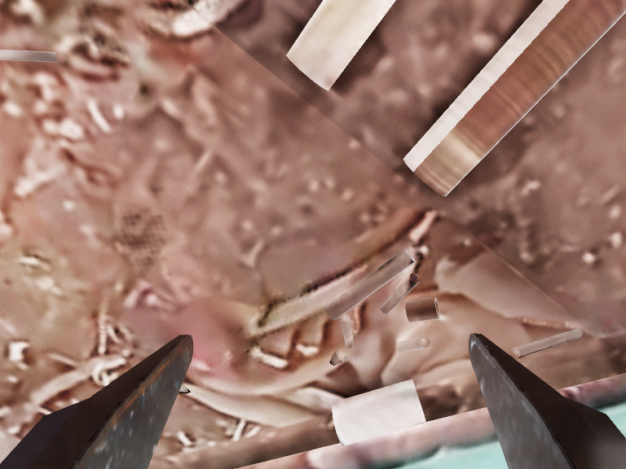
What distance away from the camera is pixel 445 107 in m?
0.146

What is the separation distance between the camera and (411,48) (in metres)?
0.137

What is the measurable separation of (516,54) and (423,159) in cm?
4.3

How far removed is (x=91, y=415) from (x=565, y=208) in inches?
7.03

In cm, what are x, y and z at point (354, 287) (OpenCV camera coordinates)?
(1.6, 2.0, 14.3)

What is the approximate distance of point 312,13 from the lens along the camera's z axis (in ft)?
0.443

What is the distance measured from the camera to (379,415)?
0.186 meters

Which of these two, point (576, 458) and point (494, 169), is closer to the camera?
point (576, 458)

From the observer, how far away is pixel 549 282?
0.178m

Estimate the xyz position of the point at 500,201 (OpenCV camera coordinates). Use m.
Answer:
(0.081, -0.014, 0.161)

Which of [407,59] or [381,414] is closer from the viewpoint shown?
[407,59]

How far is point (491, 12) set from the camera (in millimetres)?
130

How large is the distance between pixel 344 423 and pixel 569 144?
161 mm

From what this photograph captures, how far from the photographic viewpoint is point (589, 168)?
0.152m

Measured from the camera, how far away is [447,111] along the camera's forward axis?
136 millimetres

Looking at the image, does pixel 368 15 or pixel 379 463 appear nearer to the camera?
pixel 368 15

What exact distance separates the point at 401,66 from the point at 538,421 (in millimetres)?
121
